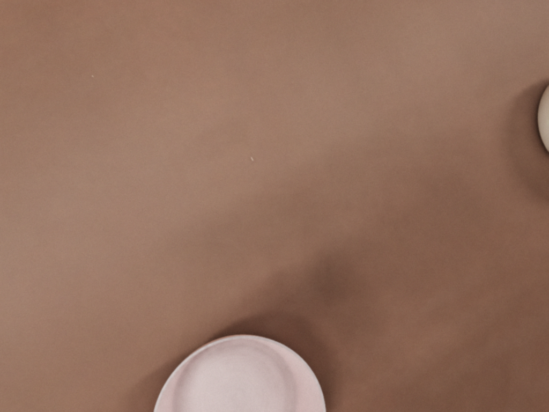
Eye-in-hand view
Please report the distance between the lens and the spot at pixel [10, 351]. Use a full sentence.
The spot at pixel [10, 351] lies at roughly 31.4 cm from the camera.
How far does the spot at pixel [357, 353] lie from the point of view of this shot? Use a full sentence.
In camera coordinates, the spot at pixel [357, 353] has a depth of 36.2 cm.
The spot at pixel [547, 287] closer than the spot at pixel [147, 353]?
No
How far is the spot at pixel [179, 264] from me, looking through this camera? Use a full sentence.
The distance from the camera to the spot at pixel [179, 264] is 33.8 cm.
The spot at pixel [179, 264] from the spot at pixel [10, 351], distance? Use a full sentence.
Taking depth into account, the spot at pixel [179, 264] and the spot at pixel [10, 351] are 13.4 cm apart.
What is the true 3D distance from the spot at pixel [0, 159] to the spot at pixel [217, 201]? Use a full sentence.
From the spot at pixel [0, 159] to the spot at pixel [217, 201] it is 16.1 cm.
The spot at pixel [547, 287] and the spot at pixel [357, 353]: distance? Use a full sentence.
From the spot at pixel [547, 287] to the spot at pixel [357, 353] it is 19.0 cm.
